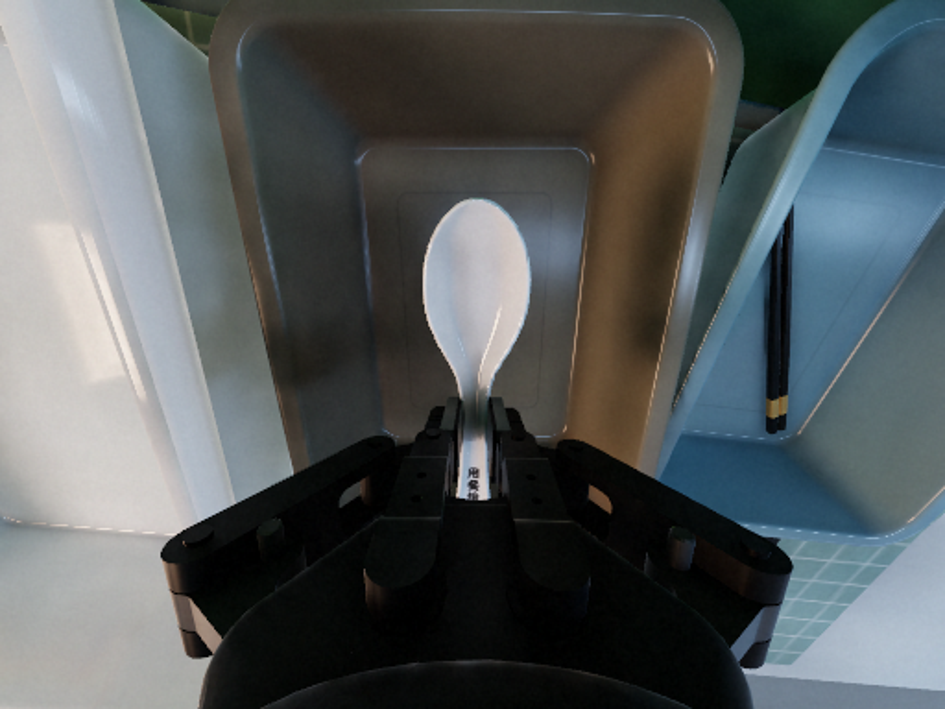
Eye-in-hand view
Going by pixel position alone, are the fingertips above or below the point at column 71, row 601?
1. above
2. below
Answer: 1
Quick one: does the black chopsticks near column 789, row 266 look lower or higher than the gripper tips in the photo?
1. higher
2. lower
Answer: 1
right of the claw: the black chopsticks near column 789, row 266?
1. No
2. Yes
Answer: 2
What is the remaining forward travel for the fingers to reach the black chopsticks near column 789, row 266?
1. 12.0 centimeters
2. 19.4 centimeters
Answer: 1
